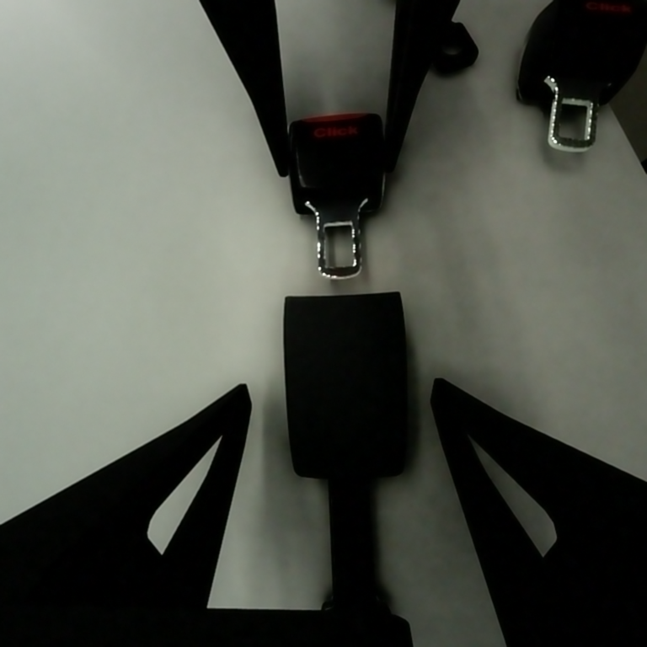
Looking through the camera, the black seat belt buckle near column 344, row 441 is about 4.0 in away.
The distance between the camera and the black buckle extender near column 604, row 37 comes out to 5.2 in.
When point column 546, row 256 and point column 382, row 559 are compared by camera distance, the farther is point column 546, row 256.
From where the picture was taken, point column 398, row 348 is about 4.0 in away.
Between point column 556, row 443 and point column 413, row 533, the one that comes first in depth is point column 556, row 443.
